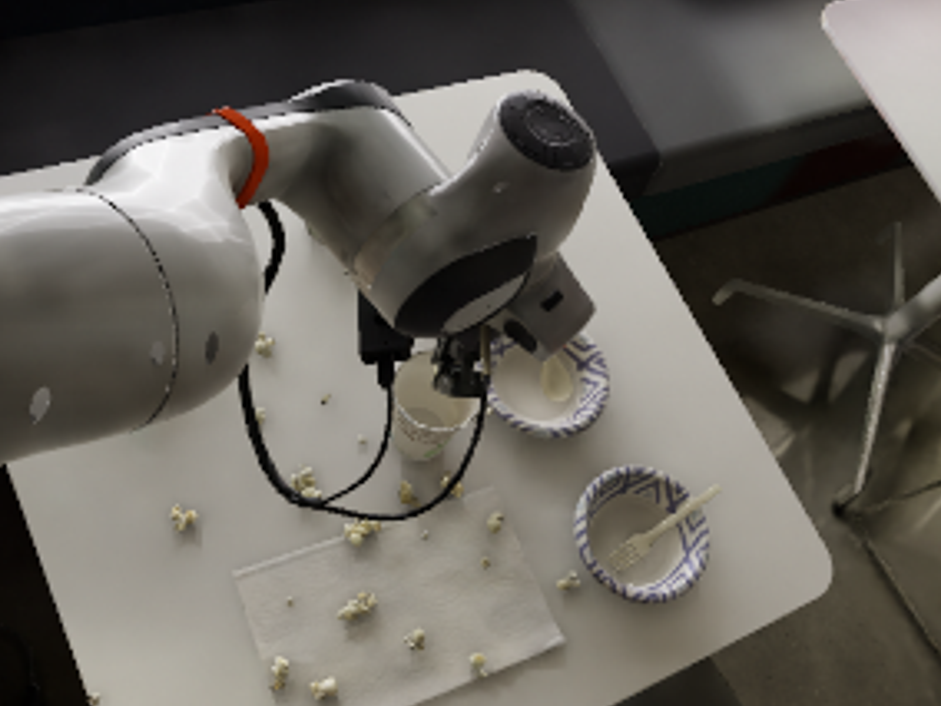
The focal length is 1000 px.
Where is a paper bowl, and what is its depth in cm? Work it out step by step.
Position in the image: (677, 561)
Edge pixels: (641, 467), (641, 603)
Span in the image = 603 − 467 = 136 px
Physical span ≈ 14.8 cm
Distance from the camera = focal length × physical span ÷ span in the image = 1000 × 14.8 ÷ 136 = 108.8 cm
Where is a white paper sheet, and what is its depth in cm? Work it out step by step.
Position in the image: (432, 591)
Edge pixels: (262, 663), (533, 573)
Span in the image = √((533 − 262)² + (663 − 573)²) = 286 px
Physical span ≈ 28.1 cm
Distance from the camera = focal length × physical span ÷ span in the image = 1000 × 28.1 ÷ 286 = 98.3 cm
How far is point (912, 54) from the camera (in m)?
1.54
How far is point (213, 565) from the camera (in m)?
0.95
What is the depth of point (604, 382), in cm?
111.4
